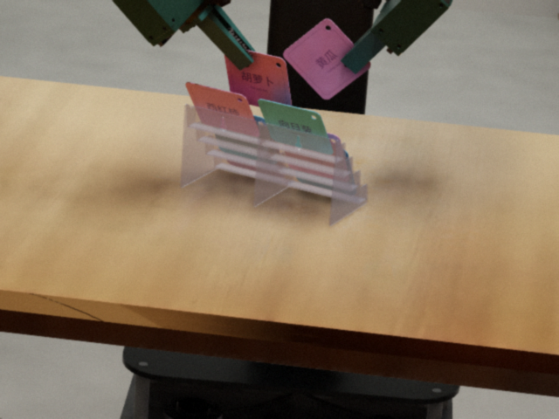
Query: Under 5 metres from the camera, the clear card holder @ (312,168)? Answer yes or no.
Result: Yes
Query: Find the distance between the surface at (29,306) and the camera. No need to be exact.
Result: ~2.2 metres
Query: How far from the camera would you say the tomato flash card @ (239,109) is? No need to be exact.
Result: ~2.5 metres
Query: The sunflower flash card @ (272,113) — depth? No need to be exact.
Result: ~2.4 metres
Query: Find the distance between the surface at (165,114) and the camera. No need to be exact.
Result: ~2.8 metres
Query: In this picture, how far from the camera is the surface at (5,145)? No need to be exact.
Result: ~2.6 metres
